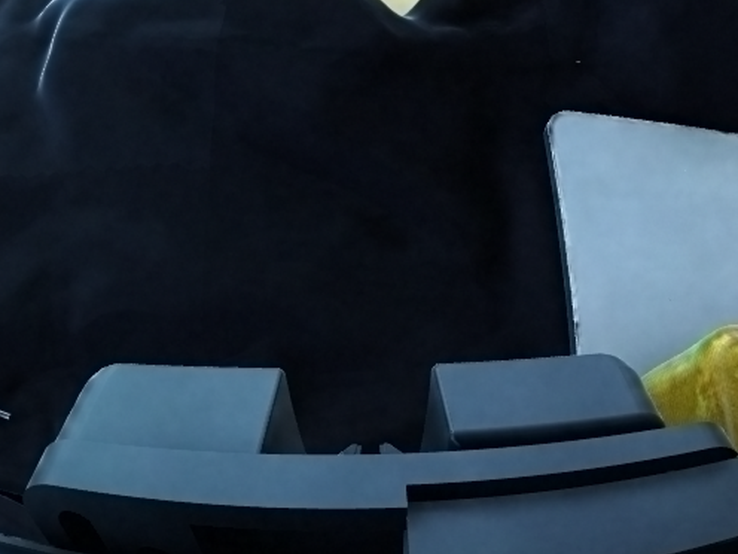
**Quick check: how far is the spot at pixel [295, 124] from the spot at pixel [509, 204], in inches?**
3.2 inches

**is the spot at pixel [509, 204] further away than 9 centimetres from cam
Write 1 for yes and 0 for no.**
1

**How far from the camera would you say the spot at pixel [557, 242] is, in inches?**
7.5 inches

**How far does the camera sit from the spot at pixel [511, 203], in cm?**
20.1 centimetres

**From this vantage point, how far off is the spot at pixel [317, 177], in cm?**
18.6 centimetres

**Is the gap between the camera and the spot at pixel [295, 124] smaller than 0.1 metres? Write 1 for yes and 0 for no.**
0

